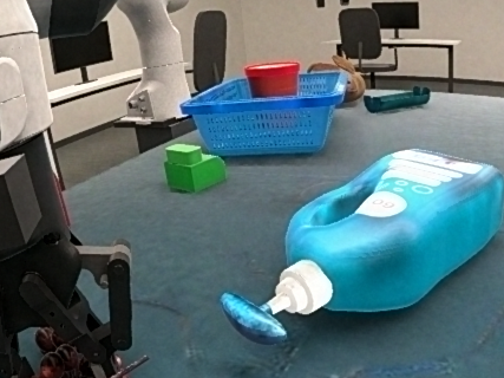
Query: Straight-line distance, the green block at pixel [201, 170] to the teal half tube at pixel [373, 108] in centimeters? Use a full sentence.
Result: The green block at pixel [201, 170] and the teal half tube at pixel [373, 108] are 51.8 centimetres apart.
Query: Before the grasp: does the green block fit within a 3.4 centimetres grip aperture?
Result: no
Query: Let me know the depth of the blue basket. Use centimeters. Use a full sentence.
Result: The blue basket has a depth from the camera of 63.6 centimetres.
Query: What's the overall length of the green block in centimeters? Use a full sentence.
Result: A ruler laid along the green block would read about 8.8 centimetres.
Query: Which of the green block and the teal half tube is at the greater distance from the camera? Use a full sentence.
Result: Of the two, the green block and the teal half tube, the farther is the teal half tube.
